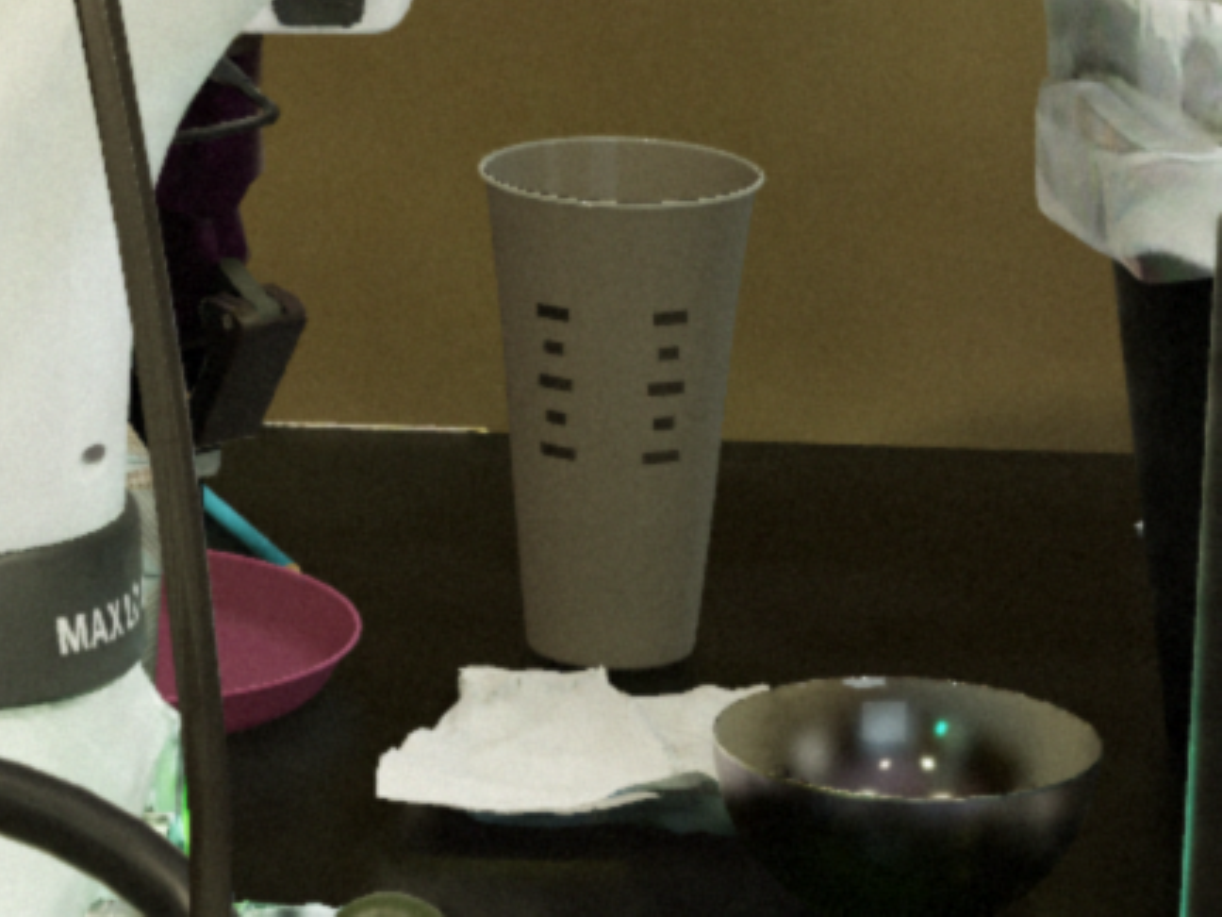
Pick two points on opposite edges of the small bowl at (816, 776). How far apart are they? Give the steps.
Actual span ≈ 11.5 cm
Edge pixels: (722, 796), (1094, 796)
Apparent span = 1094 - 722 = 372 px
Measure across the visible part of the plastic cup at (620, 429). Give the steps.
Actual span ≈ 18.9 cm
Edge pixels: (620, 135), (620, 670)
Apparent span = 670 - 135 = 535 px
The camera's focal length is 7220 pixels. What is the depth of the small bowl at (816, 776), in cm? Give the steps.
Depth = focal length × actual span / apparent span = 7220 × 11.5 / 372 = 223.2 cm
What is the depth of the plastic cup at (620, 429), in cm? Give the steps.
Depth = focal length × actual span / apparent span = 7220 × 18.9 / 535 = 255.1 cm
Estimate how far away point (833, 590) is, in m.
2.62
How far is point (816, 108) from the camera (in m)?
2.79
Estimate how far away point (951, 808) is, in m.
2.20
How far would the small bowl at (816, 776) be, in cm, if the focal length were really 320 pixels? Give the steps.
Depth = focal length × actual span / apparent span = 320 × 11.5 / 372 = 9.9 cm
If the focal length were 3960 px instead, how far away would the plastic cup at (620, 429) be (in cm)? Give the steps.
Depth = focal length × actual span / apparent span = 3960 × 18.9 / 535 = 139.9 cm
